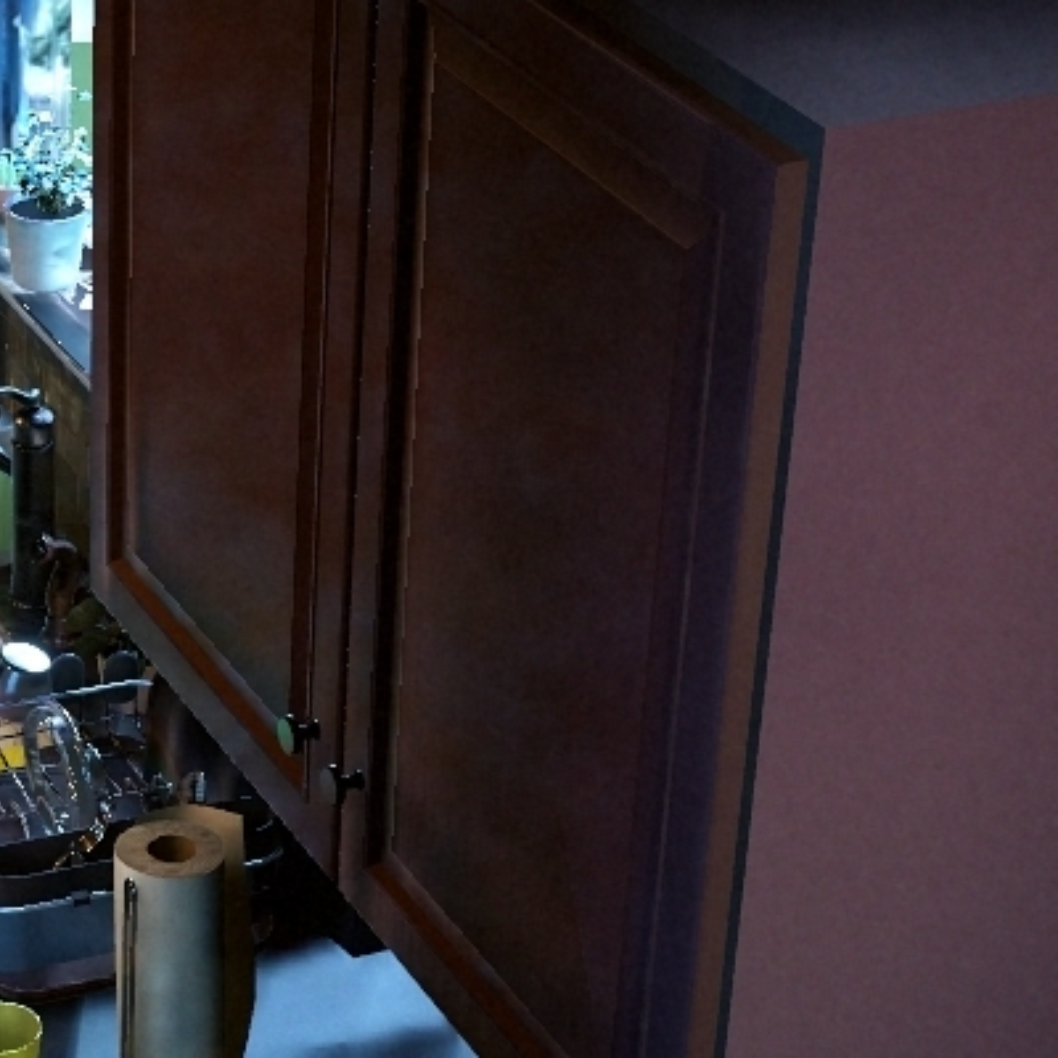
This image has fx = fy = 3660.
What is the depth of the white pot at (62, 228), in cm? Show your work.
Real size: about 19.3 cm
Edge pixels: (44, 125), (52, 293)
Size in pixels = sqrt((52 - 44)^2 + (293 - 125)^2) = 168 px
Distance = focal length * real size / size in pixels = 3660 * 19.3 / 168 = 420.5 cm
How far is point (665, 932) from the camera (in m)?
2.188
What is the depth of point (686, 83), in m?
2.019
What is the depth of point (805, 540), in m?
2.029
